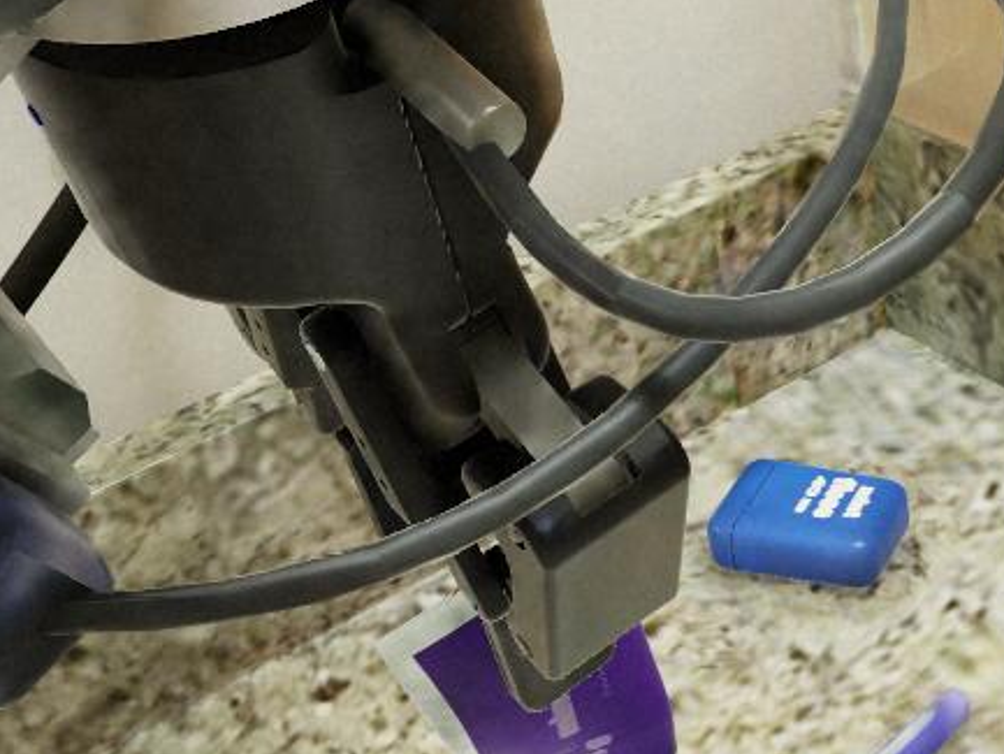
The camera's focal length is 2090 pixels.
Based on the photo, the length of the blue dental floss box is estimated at 5.4cm.
